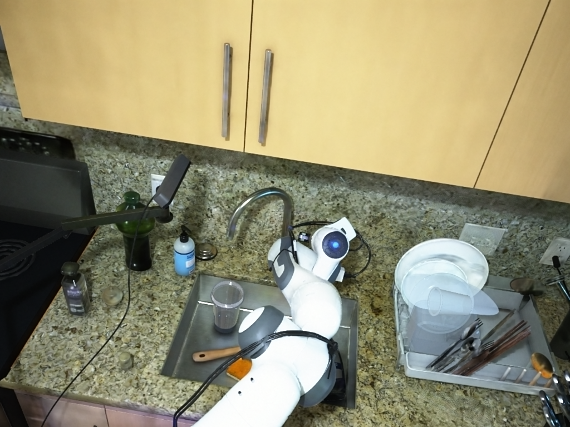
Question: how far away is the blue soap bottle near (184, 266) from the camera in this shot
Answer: 1.64 m.

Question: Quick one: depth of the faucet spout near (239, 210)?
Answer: 1.46 m.

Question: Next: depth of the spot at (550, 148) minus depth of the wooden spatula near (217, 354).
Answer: -0.55 m.

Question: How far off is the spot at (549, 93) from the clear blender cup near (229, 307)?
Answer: 1.04 m.

